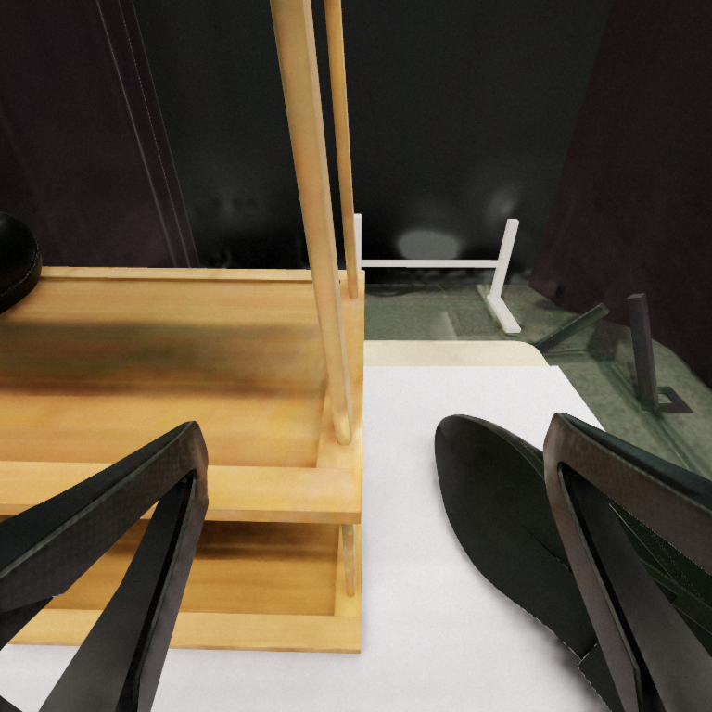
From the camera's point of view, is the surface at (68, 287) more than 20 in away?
No

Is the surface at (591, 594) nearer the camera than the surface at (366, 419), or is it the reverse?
The surface at (591, 594)

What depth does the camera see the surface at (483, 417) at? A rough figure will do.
18 in

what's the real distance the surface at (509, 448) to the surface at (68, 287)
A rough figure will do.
15 in

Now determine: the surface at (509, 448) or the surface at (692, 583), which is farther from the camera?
The surface at (509, 448)

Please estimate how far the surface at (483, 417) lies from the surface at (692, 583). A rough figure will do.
10 in

